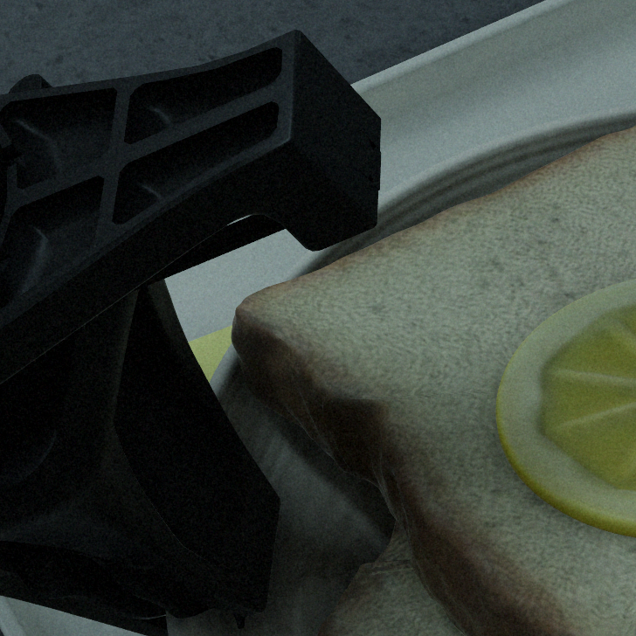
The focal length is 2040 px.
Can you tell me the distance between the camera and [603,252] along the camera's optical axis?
34.0cm

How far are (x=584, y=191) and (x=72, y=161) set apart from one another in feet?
0.36

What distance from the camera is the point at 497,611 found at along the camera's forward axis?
0.29 metres

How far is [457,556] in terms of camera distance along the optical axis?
295 mm

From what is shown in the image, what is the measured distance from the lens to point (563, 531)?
0.29 m

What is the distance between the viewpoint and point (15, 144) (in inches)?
11.03

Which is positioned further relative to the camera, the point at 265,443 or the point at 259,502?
the point at 265,443

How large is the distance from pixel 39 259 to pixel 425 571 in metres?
0.08

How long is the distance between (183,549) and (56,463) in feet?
0.14

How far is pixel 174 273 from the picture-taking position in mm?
273

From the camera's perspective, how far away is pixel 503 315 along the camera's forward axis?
1.090 ft

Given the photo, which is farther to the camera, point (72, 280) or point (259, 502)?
point (259, 502)

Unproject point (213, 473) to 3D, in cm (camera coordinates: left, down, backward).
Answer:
(1.7, 2.5, -32.7)

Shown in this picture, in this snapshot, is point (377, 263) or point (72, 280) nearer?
point (72, 280)

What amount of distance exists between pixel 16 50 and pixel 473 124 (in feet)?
0.39

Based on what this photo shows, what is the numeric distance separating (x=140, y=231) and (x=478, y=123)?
0.25 meters

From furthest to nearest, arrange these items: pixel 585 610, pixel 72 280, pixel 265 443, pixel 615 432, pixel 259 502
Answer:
1. pixel 265 443
2. pixel 259 502
3. pixel 615 432
4. pixel 585 610
5. pixel 72 280

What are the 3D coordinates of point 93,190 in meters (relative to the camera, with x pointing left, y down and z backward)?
(0.029, -0.017, -0.264)

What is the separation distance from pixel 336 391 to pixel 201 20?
8.69 inches

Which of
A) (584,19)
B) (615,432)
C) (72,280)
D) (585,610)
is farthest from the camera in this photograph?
(584,19)

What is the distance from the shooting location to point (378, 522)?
360 millimetres

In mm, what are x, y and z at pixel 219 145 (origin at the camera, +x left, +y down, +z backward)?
(12, -22, -256)

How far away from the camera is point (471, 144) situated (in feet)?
1.60
